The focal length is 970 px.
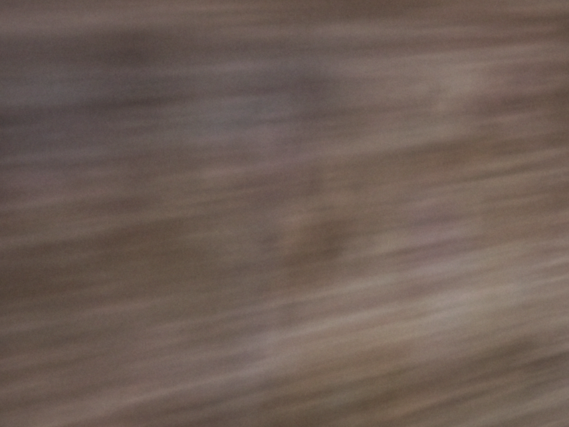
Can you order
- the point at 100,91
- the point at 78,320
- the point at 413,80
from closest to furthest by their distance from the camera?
the point at 100,91 < the point at 78,320 < the point at 413,80

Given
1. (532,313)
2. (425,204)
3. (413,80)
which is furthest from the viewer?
(532,313)

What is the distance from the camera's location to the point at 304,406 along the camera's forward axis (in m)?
0.38

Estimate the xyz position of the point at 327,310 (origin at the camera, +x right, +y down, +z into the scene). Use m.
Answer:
(0.016, 0.037, 0.370)

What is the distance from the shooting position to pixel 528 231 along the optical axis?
16.02 inches

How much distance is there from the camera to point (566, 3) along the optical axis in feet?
1.22

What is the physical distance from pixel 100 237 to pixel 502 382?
0.21 m

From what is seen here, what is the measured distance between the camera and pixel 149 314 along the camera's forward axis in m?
0.33

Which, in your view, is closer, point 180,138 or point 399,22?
point 180,138

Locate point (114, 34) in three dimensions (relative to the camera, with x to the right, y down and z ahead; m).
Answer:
(-0.051, -0.053, 0.291)

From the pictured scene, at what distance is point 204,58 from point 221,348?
10.7 centimetres

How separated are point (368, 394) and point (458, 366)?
1.82 inches

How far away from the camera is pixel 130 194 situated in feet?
1.02

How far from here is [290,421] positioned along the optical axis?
0.38 meters

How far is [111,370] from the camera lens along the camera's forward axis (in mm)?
333

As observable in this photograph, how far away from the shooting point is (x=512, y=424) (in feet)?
1.47

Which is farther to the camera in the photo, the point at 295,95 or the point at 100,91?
the point at 295,95

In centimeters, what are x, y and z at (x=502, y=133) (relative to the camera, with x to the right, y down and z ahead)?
(8.6, -3.2, 38.0)

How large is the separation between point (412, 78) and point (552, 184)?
9.3 cm

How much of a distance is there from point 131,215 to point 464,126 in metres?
0.13

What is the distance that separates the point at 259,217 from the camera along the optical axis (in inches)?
13.36

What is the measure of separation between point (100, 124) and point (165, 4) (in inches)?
1.64
